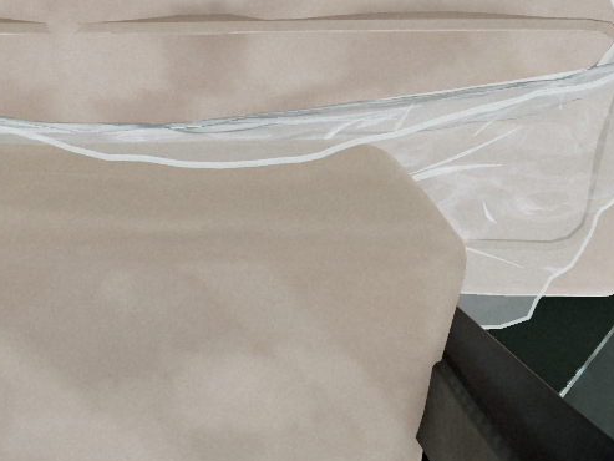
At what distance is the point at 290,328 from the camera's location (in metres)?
0.078

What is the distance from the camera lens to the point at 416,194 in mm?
80

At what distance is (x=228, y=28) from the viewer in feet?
0.377

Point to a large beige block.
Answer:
(249, 31)

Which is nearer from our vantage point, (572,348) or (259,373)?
(259,373)

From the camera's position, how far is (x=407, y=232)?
76 millimetres

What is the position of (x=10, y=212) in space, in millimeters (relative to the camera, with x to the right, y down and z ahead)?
(-24, -1, 71)

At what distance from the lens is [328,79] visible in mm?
121

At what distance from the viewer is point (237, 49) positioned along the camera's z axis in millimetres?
117

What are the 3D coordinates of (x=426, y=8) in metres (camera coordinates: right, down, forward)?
(0.015, -0.028, 0.119)

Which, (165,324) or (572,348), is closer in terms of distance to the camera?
(165,324)

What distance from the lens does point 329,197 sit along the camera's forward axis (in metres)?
0.078

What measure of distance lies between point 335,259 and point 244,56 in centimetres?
5.0

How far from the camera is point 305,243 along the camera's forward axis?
0.244 feet

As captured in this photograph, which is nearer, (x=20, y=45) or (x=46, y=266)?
(x=46, y=266)
